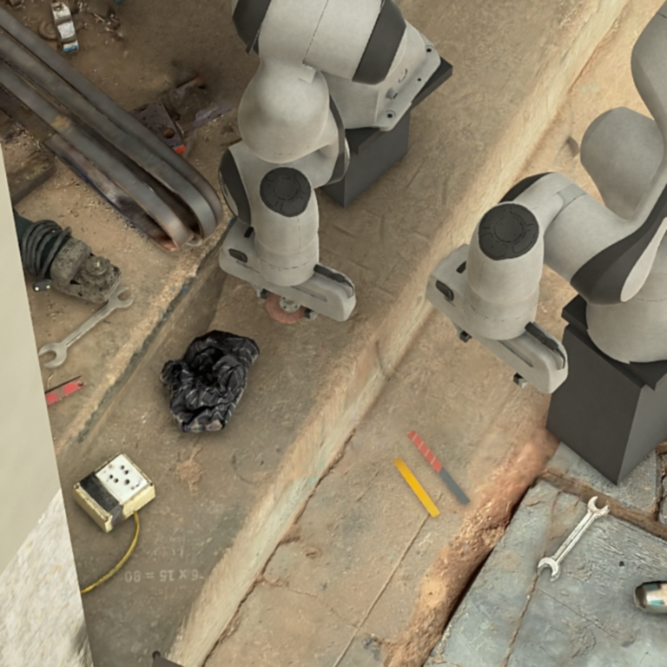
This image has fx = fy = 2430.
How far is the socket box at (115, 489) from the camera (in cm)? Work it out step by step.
Real span ≈ 9.5 cm
Edges: (86, 512), (140, 471)
Span in pixels = √((140 − 86)² + (512 − 471)²) = 68 px
Depth = focal length × real span ÷ span in pixels = 2430 × 9.5 ÷ 68 = 339.5 cm
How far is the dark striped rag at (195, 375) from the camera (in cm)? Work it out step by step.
Real span ≈ 11.9 cm
Edges: (165, 362), (241, 395)
Span in pixels = √((241 − 165)² + (395 − 362)²) = 83 px
Depth = focal length × real span ÷ span in pixels = 2430 × 11.9 ÷ 83 = 348.4 cm
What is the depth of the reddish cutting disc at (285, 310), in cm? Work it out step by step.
Real span ≈ 5.9 cm
Edges: (265, 302), (302, 318)
Span in pixels = √((302 − 265)² + (318 − 302)²) = 40 px
Depth = focal length × real span ÷ span in pixels = 2430 × 5.9 ÷ 40 = 358.4 cm
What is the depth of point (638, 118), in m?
3.076
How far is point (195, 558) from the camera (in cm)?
335.5
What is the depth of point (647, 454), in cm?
360.9
